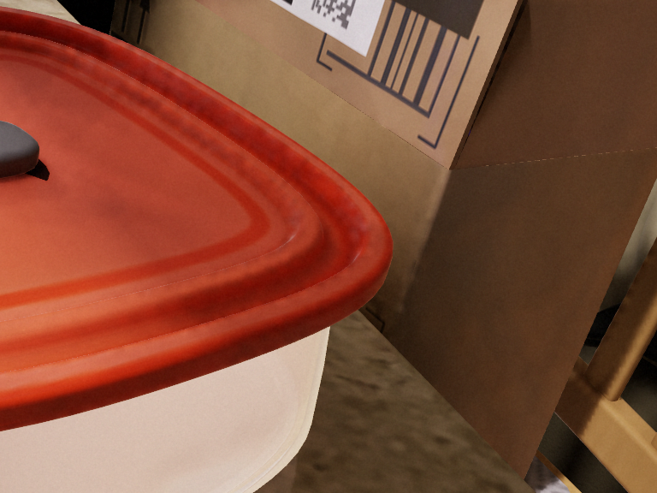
what depth is the spot at x=94, y=307 at
[mm]
=> 189 mm
what depth is the spot at x=459, y=98 at
[mm]
=> 414 mm
what depth is the spot at x=406, y=252 at
[mm]
=> 442 mm
what depth is the spot at x=578, y=106 at
[mm]
=> 455 mm
what depth is the spot at x=212, y=149 at
[mm]
=> 268 mm
what depth is the spot at x=274, y=61 at
[mm]
=> 488 mm
Estimate, in the real 3D scene, the distance from the spot at x=212, y=149 to the spot at x=50, y=217. [mm]
=> 60 mm
What is the depth value of the spot at x=50, y=217 in mm?
=> 218 mm
